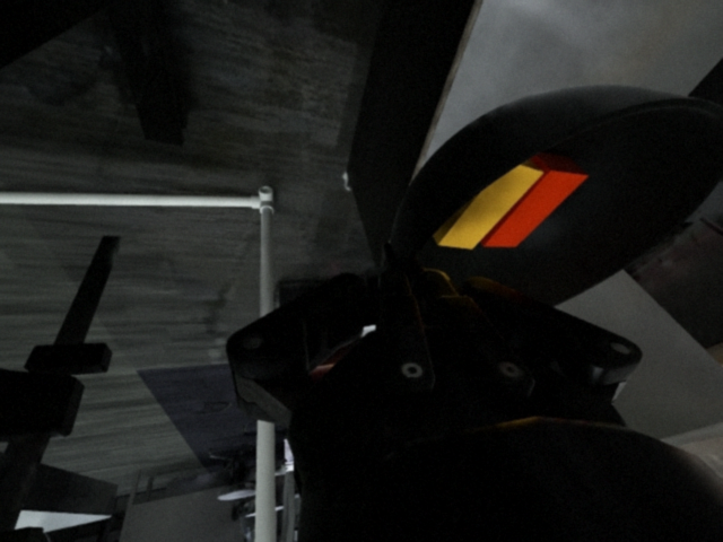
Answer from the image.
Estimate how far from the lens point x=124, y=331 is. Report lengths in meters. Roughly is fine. The camera is 1.33m from point x=124, y=331.
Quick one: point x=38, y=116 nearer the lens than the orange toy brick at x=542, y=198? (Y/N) N
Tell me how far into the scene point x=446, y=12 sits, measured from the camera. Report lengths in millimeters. About 408mm from the camera.
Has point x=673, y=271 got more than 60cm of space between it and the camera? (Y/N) Y
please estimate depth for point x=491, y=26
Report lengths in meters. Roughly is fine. 0.24m or so.
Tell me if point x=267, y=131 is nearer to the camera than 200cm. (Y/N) Y
